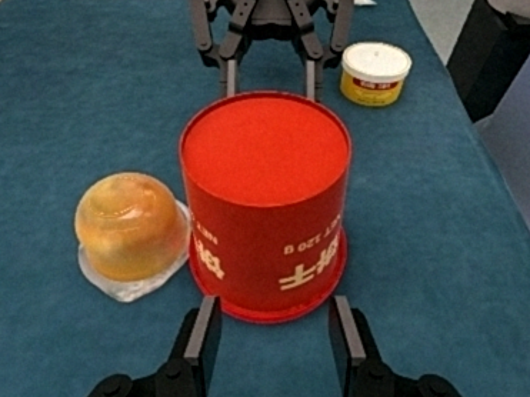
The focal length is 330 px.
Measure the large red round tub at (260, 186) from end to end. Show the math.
True span ≈ 14.5 cm
Edge pixels: (265, 91), (265, 315)
Apparent span = 315 - 91 = 224 px
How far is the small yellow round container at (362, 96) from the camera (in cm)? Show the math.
True span ≈ 6.7 cm
Edge pixels: (340, 85), (398, 94)
Apparent span = sqrt((398 - 340)^2 + (94 - 85)^2) = 59 px
Distance from the camera = focal length * true span / apparent span = 330 * 6.7 / 59 = 37.5 cm
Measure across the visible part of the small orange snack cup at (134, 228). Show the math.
True span ≈ 8.9 cm
Edge pixels: (86, 276), (171, 192)
Apparent span = sqrt((171 - 86)^2 + (276 - 192)^2) = 120 px
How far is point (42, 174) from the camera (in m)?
0.307
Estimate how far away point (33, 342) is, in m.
0.213
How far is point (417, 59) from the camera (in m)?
0.451
